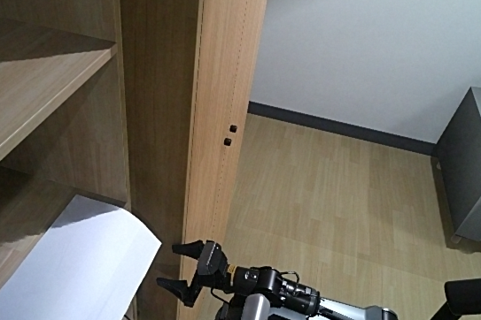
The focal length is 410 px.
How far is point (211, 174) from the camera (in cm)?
112.6
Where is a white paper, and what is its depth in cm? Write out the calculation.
Location: (71, 288)
Edges: (25, 257), (125, 312)
Size in pixels = √((125 - 25)² + (312 - 257)²) = 114 px
Actual size ≈ 19.6 cm
Distance = focal length × actual size / size in pixels = 410 × 19.6 / 114 = 70.5 cm
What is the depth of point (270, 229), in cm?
226.5
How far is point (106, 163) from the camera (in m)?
0.770
